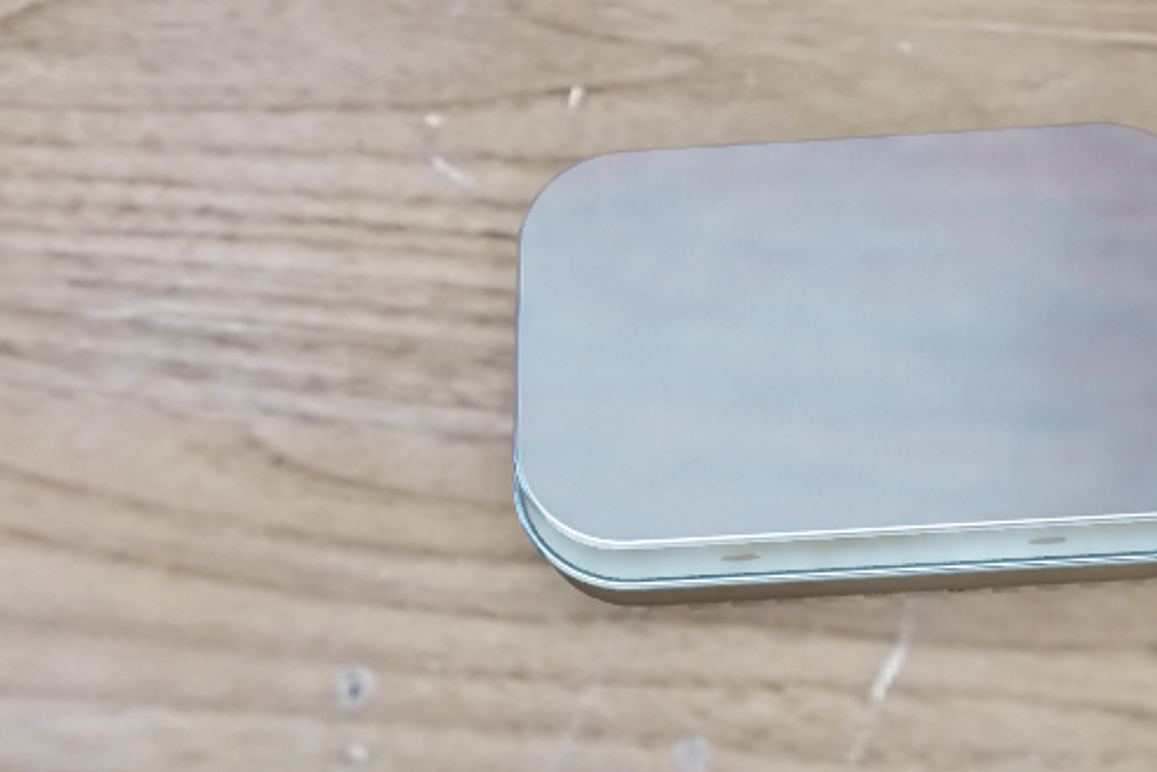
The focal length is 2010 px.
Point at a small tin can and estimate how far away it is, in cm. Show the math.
Location: (892, 341)
Opposite edges: (868, 136), (893, 593)
Size in pixels = √((893 - 868)² + (593 - 136)²) = 458 px
Actual size ≈ 6.2 cm
Depth = focal length × actual size / size in pixels = 2010 × 6.2 / 458 = 27.2 cm
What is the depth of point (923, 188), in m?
0.28
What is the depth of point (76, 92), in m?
0.32
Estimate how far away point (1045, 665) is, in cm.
26.0
